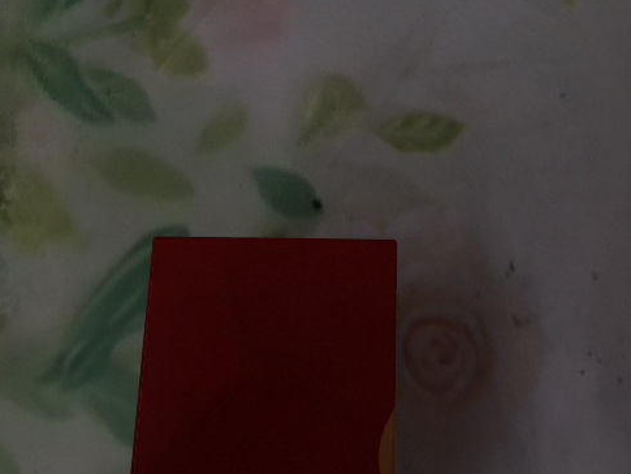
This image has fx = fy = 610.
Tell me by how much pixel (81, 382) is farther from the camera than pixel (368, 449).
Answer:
10.0 centimetres
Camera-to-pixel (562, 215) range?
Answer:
21.4 centimetres
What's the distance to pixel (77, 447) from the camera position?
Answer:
19.9 centimetres
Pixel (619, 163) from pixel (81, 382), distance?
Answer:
20.2 centimetres
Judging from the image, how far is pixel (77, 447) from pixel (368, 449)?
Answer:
13.4 centimetres
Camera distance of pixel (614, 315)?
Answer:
20.8 centimetres
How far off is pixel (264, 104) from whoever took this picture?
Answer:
22.0 centimetres
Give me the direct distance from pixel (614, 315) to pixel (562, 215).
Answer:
3.8 centimetres
